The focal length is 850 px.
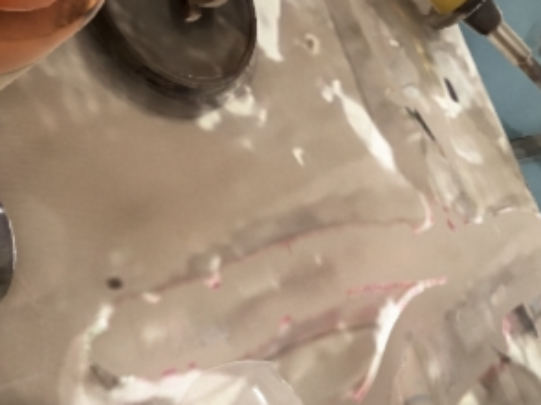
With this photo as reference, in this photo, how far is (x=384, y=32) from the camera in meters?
0.288

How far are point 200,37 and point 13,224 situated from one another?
0.232 feet

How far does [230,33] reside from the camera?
222 mm

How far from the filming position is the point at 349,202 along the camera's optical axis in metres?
0.247

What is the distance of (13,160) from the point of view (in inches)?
6.89

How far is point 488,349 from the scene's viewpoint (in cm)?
27.6

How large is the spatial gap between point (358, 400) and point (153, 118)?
0.296ft

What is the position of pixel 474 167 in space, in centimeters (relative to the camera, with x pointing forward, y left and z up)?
(30.4, -7.3, 1.3)

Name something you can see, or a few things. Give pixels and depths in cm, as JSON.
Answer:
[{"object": "yellow soldering iron", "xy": [461, 0], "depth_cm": 29.1}]

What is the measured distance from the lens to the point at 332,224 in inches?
9.42

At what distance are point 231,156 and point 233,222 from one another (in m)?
0.018

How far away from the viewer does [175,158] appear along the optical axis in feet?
0.674

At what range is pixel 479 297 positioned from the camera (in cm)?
28.1

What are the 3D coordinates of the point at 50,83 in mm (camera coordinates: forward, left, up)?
(186, 48, 26)

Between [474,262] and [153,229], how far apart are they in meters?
0.131
